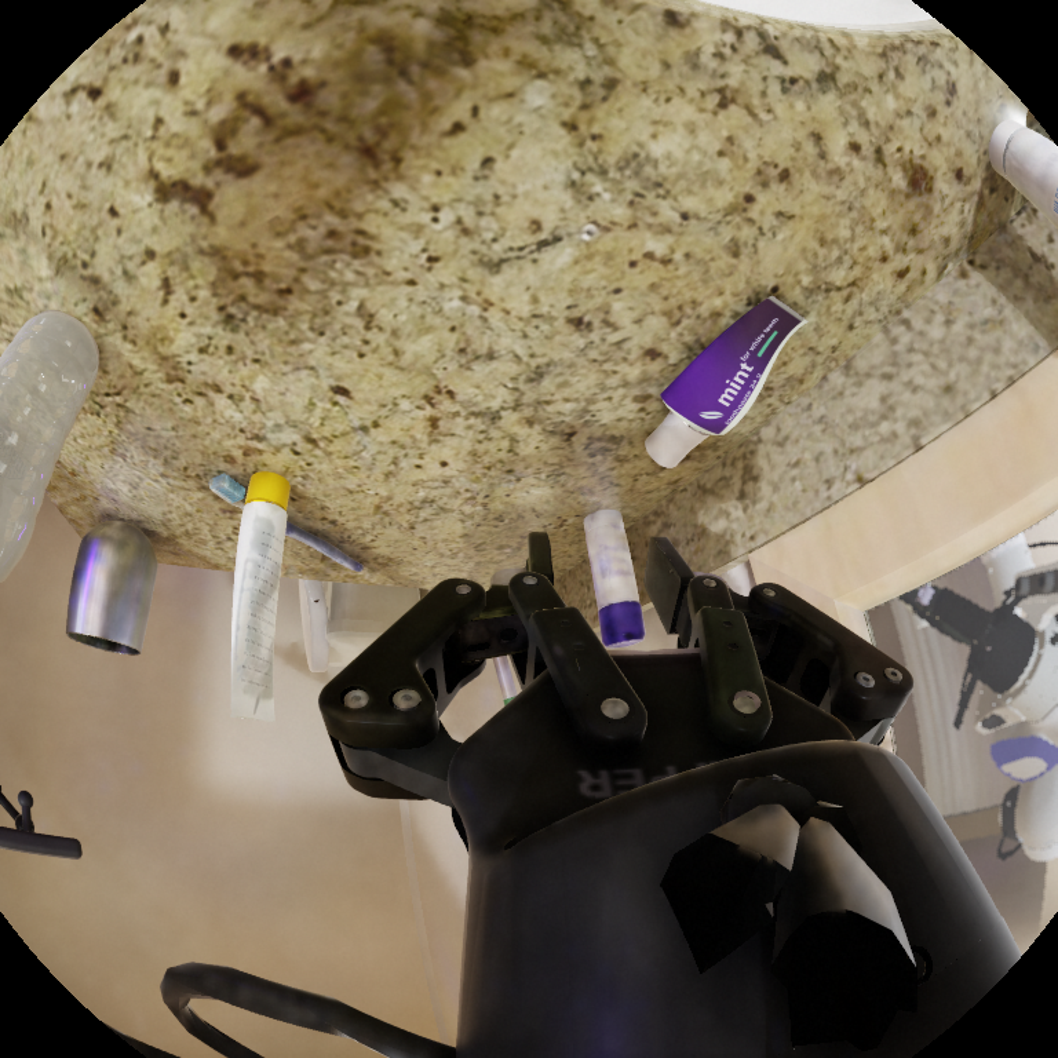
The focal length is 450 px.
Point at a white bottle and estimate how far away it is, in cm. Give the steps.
Pixel: (608, 577)
Opposite edges: (589, 561), (629, 553)
Size in the image = √((629 − 589)² + (561 − 553)²) = 41 px
Real size ≈ 3.4 cm
Depth = focal length × real size / size in the image = 450 × 3.4 / 41 = 37.3 cm
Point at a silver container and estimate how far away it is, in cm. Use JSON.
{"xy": [99, 616], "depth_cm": 23.9}
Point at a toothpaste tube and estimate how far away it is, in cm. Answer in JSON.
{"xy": [751, 340], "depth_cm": 20.5}
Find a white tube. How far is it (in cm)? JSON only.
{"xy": [251, 667], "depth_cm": 22.1}
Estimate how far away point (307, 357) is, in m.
0.195
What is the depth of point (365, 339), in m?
0.193
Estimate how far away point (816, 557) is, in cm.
24.6
